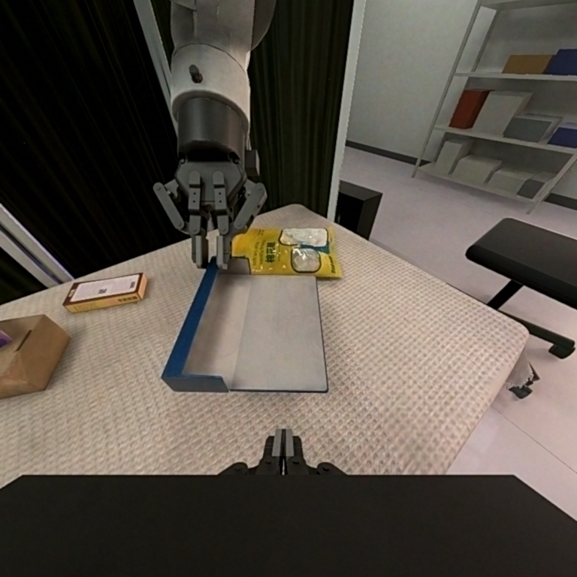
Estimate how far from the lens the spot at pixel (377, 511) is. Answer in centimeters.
3.3 cm
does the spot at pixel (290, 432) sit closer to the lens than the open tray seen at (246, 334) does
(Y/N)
Y
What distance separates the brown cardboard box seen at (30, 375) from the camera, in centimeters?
27.4 cm
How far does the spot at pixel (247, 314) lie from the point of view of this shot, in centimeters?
25.6 cm
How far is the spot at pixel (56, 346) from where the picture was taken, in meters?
0.316 m
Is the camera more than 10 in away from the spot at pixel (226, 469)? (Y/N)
N
